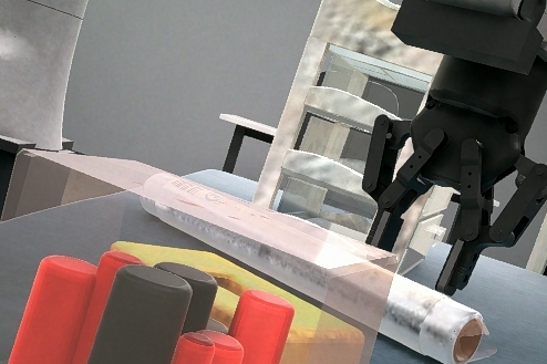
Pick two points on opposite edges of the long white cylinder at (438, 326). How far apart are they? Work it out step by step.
Physical size ≈ 3.6 cm
Edges: (426, 354), (451, 299)
Size in the image = sqrt((451 - 426)^2 + (354 - 299)^2) = 60 px
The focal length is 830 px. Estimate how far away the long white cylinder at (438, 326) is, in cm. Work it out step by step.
Distance = focal length * physical size / size in the image = 830 * 3.6 / 60 = 49.8 cm
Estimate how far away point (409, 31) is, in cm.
53.9
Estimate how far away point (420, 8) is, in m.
0.539
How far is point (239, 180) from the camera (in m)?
1.203
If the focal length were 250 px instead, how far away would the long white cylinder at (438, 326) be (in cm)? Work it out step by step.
Distance = focal length * physical size / size in the image = 250 * 3.6 / 60 = 15.0 cm
